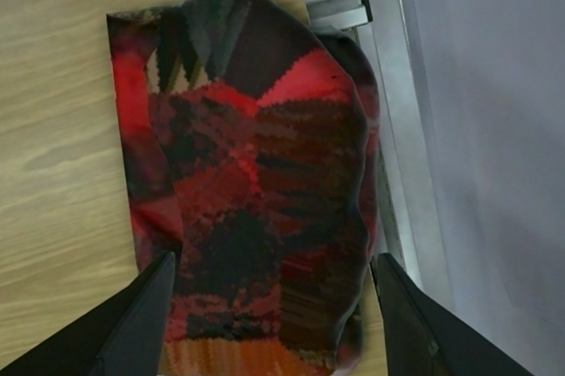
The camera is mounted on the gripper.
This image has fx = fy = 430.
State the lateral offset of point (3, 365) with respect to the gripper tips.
18.5 centimeters to the left
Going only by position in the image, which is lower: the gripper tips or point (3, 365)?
point (3, 365)
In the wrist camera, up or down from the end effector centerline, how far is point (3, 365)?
11.8 centimeters down
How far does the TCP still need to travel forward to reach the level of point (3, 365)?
roughly 11.9 centimeters
